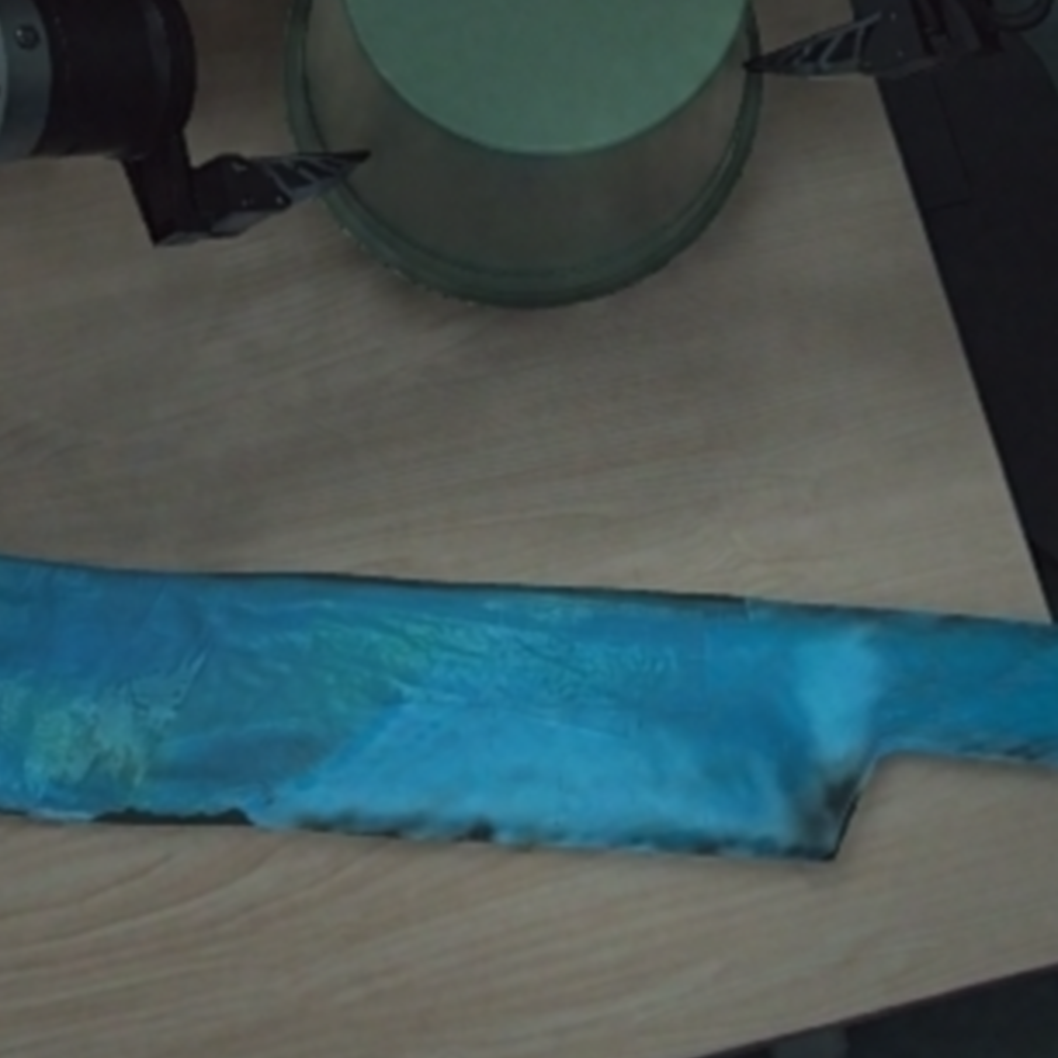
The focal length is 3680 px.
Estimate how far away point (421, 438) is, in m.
1.662
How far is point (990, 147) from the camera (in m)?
2.320
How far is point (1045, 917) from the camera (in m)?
1.588
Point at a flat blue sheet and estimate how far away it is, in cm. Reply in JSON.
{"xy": [424, 657], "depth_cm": 162.4}
